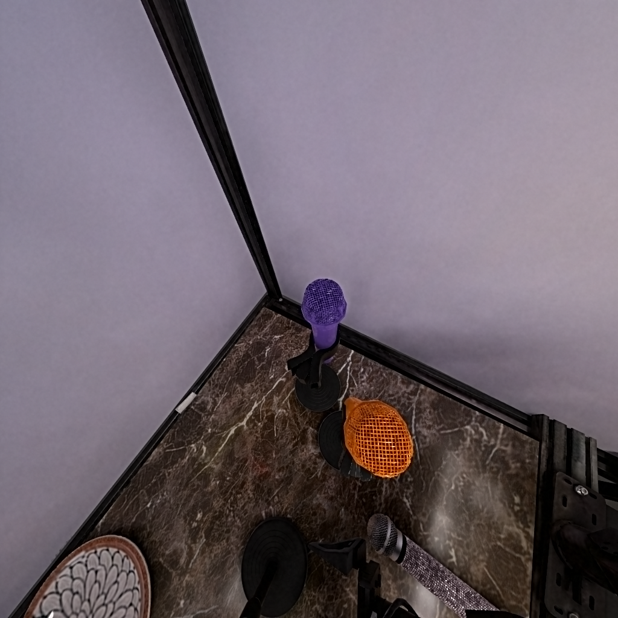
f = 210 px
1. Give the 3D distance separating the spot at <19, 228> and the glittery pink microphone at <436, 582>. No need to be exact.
70 cm
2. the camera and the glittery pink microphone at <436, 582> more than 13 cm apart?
Yes
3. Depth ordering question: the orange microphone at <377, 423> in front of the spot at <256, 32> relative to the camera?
Yes
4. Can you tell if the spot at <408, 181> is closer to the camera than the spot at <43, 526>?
Yes
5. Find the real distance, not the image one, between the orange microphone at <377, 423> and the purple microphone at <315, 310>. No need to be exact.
11 cm
